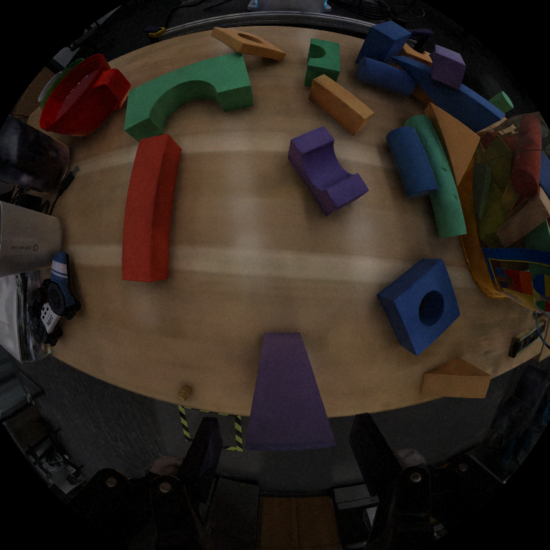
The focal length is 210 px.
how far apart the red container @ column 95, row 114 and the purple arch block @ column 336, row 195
About 34.4cm.
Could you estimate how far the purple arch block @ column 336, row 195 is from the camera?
About 16.7cm.
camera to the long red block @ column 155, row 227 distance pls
About 17.5cm.
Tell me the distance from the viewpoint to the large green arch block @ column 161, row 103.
About 16.8cm.
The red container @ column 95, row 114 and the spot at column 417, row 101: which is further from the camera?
The spot at column 417, row 101.
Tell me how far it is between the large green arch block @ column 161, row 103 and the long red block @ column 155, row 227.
About 15.8cm.
